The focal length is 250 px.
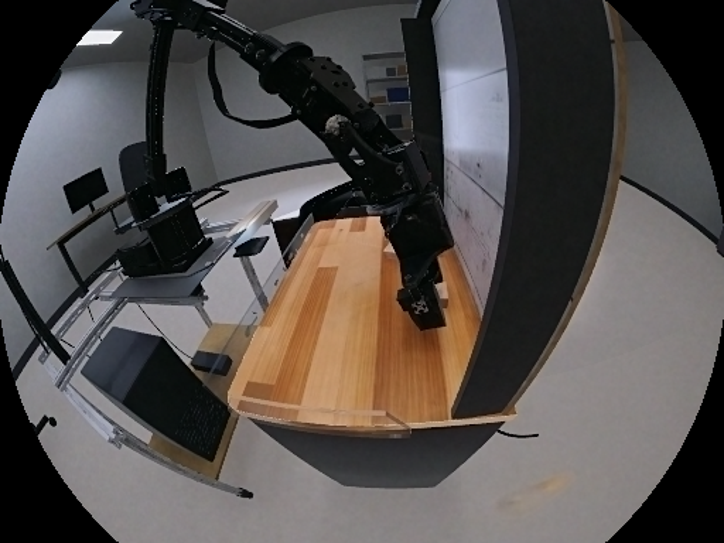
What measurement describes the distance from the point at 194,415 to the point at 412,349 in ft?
1.641

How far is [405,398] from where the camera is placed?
0.183m

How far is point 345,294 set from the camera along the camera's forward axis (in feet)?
0.991

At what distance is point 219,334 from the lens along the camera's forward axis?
2.540 ft

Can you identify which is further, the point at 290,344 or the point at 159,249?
the point at 159,249

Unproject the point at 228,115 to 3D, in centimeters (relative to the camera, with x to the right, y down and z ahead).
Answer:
(-11.2, -13.1, 16.1)

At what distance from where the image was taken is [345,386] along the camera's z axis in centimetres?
19.9

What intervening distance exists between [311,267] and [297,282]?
35mm

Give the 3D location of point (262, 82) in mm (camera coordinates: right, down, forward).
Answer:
(-72, -137, 136)

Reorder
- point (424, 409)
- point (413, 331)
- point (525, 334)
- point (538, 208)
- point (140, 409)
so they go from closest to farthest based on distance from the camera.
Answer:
point (538, 208)
point (525, 334)
point (424, 409)
point (413, 331)
point (140, 409)

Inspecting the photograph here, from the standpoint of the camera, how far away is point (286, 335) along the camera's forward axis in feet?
0.840

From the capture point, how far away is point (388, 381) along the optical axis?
0.654 feet

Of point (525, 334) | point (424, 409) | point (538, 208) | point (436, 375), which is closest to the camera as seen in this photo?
point (538, 208)

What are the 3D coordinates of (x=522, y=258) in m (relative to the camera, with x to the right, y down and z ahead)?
(0.058, -0.005, 0.078)

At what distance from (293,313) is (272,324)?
2.9cm

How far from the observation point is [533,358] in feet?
0.365

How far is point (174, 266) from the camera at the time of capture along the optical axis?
0.300 m

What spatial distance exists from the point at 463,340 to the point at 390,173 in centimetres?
16.7

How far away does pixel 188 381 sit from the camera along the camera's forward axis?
1.331ft

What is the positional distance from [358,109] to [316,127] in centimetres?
3.3

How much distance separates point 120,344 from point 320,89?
0.596 m

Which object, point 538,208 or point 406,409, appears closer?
point 538,208

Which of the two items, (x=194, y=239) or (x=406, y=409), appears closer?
(x=406, y=409)
